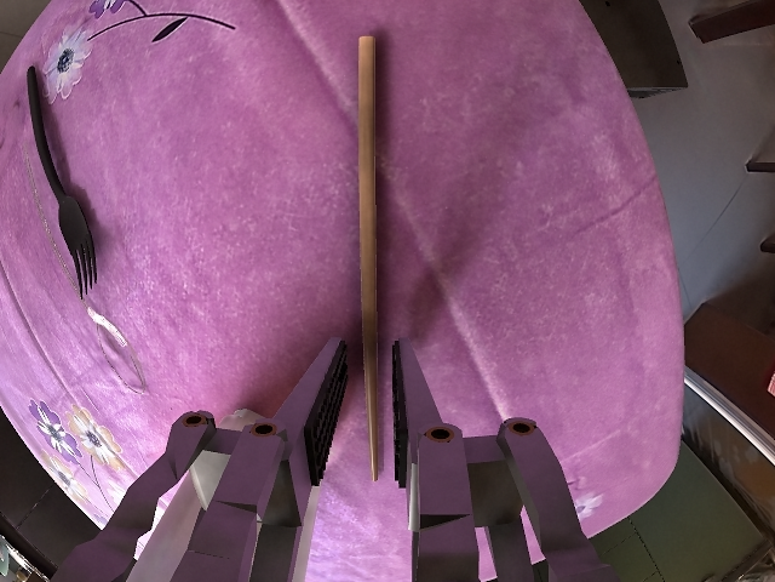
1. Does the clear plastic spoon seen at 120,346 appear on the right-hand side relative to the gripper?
No.
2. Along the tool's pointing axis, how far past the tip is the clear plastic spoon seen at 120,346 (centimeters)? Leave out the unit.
0.9
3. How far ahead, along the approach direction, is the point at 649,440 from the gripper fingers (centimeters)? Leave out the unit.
2.3
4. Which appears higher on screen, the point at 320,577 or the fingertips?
The fingertips.
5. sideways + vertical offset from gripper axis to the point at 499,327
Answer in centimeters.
right by 6.1 and up by 1.3
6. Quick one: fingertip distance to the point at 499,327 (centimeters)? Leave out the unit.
6.3
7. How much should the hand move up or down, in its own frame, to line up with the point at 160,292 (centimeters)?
up by 3.0
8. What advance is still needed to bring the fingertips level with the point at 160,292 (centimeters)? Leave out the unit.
0.5
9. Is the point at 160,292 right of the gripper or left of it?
left
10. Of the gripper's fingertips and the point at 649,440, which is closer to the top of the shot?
The gripper's fingertips.
